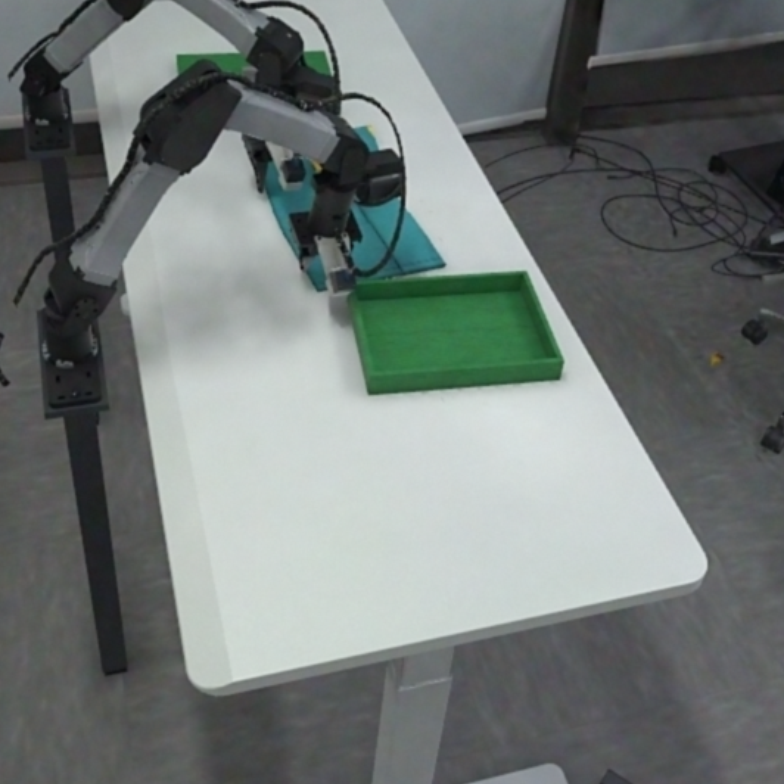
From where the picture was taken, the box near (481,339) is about 5.6 ft away.
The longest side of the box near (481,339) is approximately 1.0 ft.
